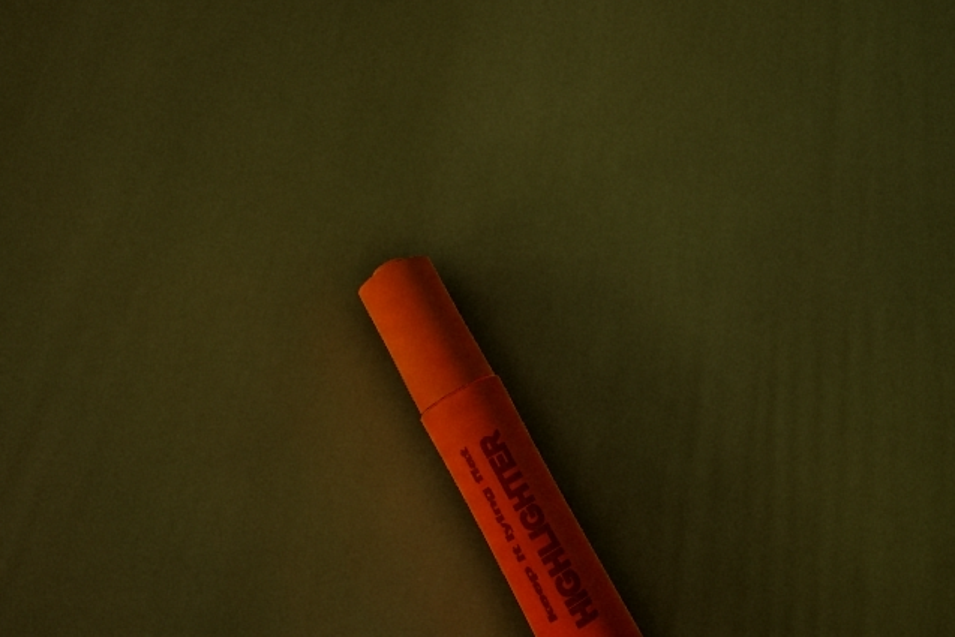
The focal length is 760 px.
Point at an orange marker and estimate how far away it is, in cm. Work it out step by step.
Pixel: (499, 481)
Opposite edges: (490, 546), (567, 503)
Size in pixels = √((567 - 490)² + (546 - 503)²) = 88 px
Actual size ≈ 1.6 cm
Distance = focal length · actual size / size in pixels = 760 · 1.6 / 88 = 13.8 cm
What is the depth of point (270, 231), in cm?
16.1
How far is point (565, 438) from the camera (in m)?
0.155
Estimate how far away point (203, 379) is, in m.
0.150
